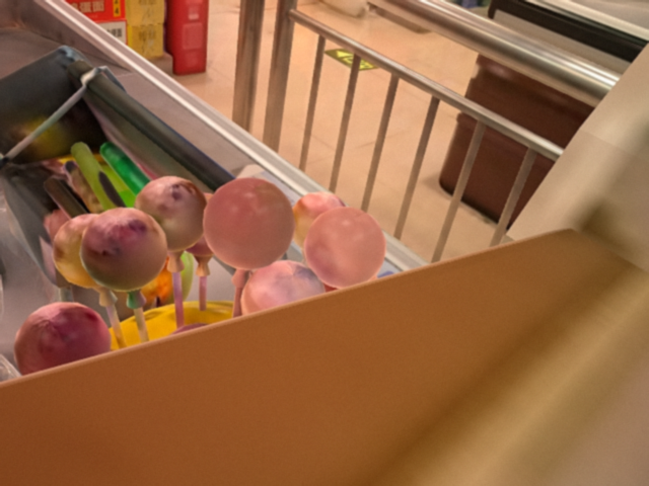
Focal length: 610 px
the green pen at pixel (123,160) or the lollipop at pixel (133,255) nearer to camera
A: the lollipop
B: the green pen
-> A
Which is closer: pixel (416,169), pixel (69,184)?
A: pixel (69,184)
B: pixel (416,169)
-> A
In three-dimensional space, how far apart are pixel (416,169) and pixel (81,99)?
A: 699 millimeters
B: 1345 millimeters
-> B
Guess how far pixel (446,92) is from the lens.
A: 6732 millimeters
B: 1507 millimeters
C: 14230 millimeters
D: 3185 millimeters
-> B
Which lies at the greater depth: pixel (179,113) or pixel (81,99)?
A: pixel (179,113)
B: pixel (81,99)
-> A
